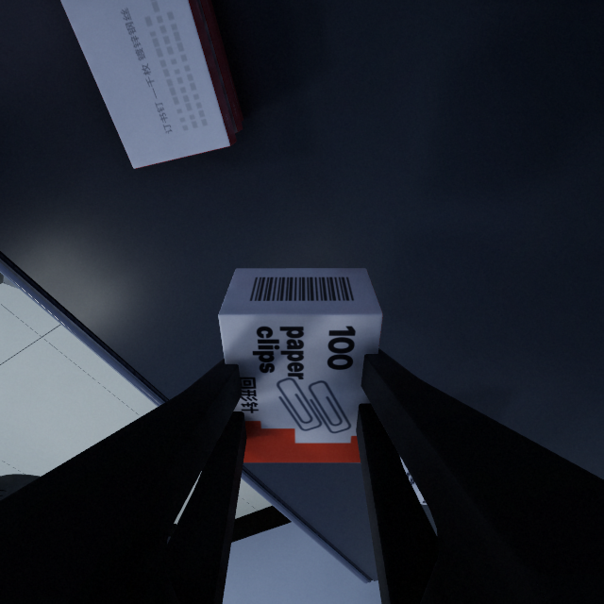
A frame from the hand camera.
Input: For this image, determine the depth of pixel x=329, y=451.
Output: approximately 10.1cm
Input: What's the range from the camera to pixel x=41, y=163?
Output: approximately 16.2cm
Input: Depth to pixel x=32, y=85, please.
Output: approximately 14.6cm
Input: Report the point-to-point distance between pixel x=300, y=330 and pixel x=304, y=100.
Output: approximately 11.3cm
